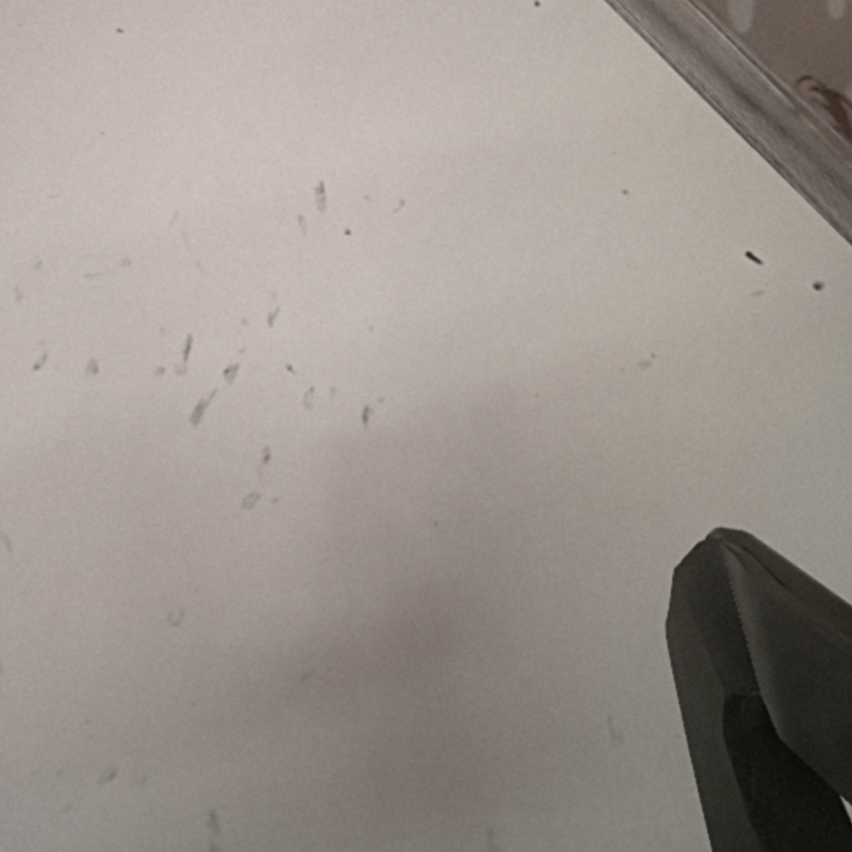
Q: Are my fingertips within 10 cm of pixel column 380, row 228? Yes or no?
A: No.
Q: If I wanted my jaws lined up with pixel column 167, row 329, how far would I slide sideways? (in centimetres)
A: left 3.4
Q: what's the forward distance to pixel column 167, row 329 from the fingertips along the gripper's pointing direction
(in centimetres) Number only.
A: 16.9
